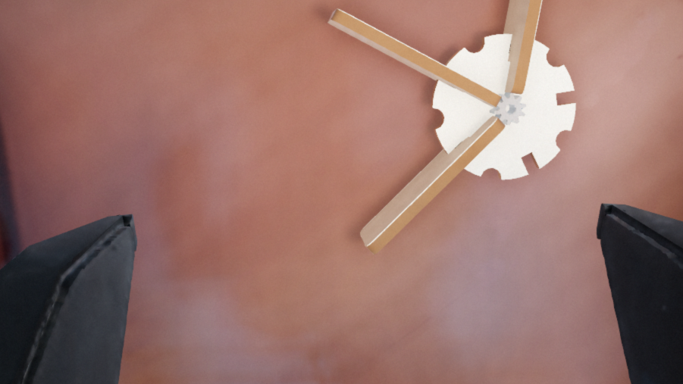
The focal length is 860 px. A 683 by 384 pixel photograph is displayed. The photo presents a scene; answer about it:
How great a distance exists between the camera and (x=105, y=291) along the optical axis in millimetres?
107

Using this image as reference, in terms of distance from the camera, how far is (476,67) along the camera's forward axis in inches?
6.50

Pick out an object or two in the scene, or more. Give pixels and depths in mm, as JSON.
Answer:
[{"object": "partly assembled paddle wheel", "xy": [499, 113], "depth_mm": 162}]

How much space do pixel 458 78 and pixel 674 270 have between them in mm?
70

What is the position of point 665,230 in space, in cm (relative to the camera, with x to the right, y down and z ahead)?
(4.1, 0.5, 10.7)

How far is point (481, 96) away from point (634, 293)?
0.058 meters

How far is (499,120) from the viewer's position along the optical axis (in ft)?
0.526

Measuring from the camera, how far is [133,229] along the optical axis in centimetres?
12.3

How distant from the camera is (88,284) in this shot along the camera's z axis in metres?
0.099

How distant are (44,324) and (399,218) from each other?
3.35 inches

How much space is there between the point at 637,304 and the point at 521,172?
0.063 metres

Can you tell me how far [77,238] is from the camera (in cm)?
10.8

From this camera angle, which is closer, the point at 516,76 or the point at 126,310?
the point at 126,310

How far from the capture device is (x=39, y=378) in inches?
3.23

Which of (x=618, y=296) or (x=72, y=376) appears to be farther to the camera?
(x=618, y=296)

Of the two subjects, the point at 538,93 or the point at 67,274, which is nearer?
the point at 67,274

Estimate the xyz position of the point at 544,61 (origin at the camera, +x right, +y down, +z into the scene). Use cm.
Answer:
(3.9, -2.5, 16.6)

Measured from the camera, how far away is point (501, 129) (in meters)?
0.160
